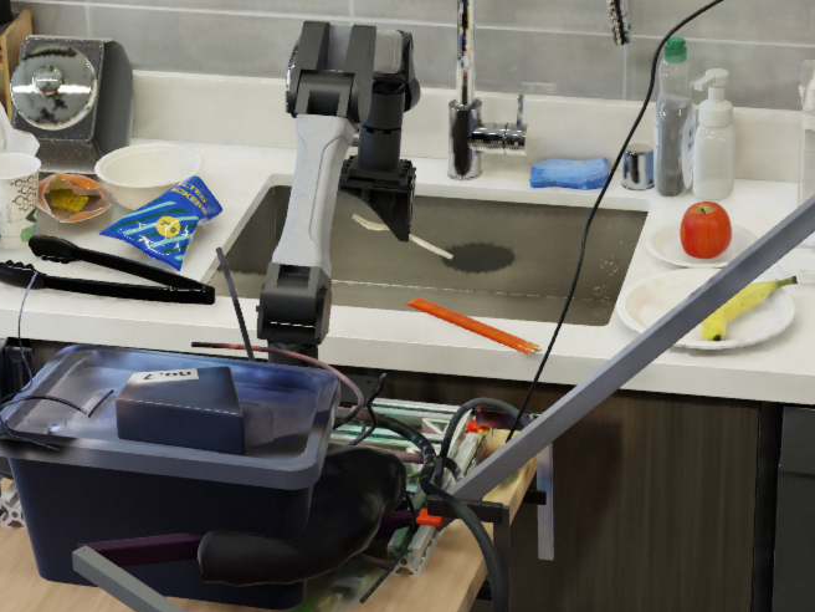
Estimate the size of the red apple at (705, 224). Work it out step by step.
Actual size ≈ 8.1 cm
Opposite edges: (705, 201), (705, 259)
Apparent size = 259 - 201 = 58 px
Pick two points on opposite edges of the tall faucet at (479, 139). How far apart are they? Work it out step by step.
Actual size ≈ 11.7 cm
Opposite edges: (448, 139), (530, 141)
Apparent size = √((530 - 448)² + (141 - 139)²) = 82 px
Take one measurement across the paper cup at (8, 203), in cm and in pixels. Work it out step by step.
Actual size ≈ 13.3 cm
Opposite edges: (8, 153), (8, 248)
Apparent size = 248 - 153 = 95 px
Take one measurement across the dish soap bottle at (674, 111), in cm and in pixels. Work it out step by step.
Actual size ≈ 19.4 cm
Opposite edges: (672, 197), (676, 63)
Apparent size = √((676 - 672)² + (197 - 63)²) = 134 px
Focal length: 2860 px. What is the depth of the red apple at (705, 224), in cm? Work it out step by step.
Distance = focal length × actual size / apparent size = 2860 × 8.1 / 58 = 399.4 cm
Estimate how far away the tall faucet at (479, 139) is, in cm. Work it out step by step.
Distance = focal length × actual size / apparent size = 2860 × 11.7 / 82 = 408.1 cm
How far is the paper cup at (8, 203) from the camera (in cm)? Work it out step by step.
Distance = focal length × actual size / apparent size = 2860 × 13.3 / 95 = 400.4 cm
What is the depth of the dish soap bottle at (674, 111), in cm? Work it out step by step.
Distance = focal length × actual size / apparent size = 2860 × 19.4 / 134 = 414.1 cm
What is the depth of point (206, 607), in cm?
314.8
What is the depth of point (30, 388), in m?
3.202
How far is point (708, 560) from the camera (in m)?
3.707
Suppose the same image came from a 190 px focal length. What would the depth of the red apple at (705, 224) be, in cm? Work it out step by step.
Distance = focal length × actual size / apparent size = 190 × 8.1 / 58 = 26.5 cm
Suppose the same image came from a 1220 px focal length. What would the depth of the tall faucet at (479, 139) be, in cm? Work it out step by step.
Distance = focal length × actual size / apparent size = 1220 × 11.7 / 82 = 174.1 cm
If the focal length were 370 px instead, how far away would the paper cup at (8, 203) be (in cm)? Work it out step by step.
Distance = focal length × actual size / apparent size = 370 × 13.3 / 95 = 51.8 cm
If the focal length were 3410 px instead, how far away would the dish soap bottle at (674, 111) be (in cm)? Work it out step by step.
Distance = focal length × actual size / apparent size = 3410 × 19.4 / 134 = 493.7 cm
